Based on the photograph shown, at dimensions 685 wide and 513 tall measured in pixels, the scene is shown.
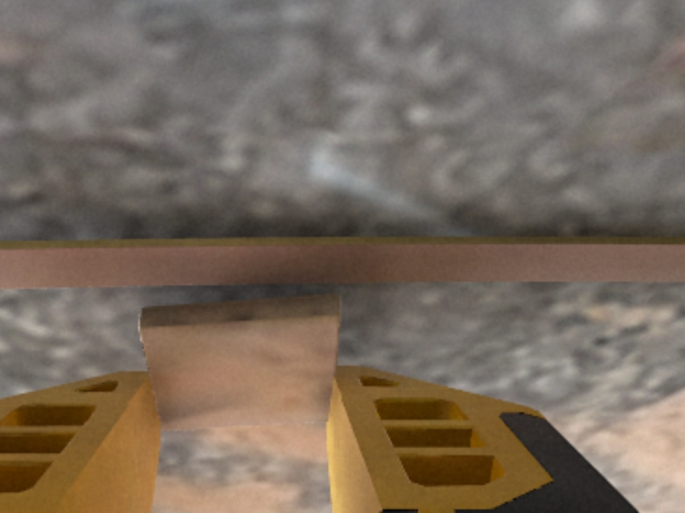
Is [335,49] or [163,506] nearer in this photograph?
[335,49]

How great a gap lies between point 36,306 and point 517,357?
7.7cm

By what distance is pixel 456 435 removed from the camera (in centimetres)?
13.1

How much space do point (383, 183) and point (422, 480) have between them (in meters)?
0.040

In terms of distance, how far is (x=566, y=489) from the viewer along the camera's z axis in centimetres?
10.9

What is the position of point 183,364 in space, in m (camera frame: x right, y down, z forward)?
(-0.023, 0.016, 0.151)

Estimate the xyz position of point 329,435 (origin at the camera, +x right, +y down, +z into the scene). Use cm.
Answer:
(-0.2, 2.8, 16.3)

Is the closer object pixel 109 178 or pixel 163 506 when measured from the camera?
pixel 109 178

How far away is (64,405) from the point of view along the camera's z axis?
140 mm

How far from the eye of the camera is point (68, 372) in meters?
0.168

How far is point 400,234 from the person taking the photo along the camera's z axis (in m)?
0.147

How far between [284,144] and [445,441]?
42 mm

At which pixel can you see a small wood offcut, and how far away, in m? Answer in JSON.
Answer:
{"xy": [213, 387], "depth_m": 0.156}

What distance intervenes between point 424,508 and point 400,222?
52mm

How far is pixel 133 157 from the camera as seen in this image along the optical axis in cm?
13.2

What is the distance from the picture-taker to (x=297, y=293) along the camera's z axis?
15.6 centimetres

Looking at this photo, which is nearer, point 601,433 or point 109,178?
point 109,178

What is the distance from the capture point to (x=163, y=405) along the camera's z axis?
15.9cm
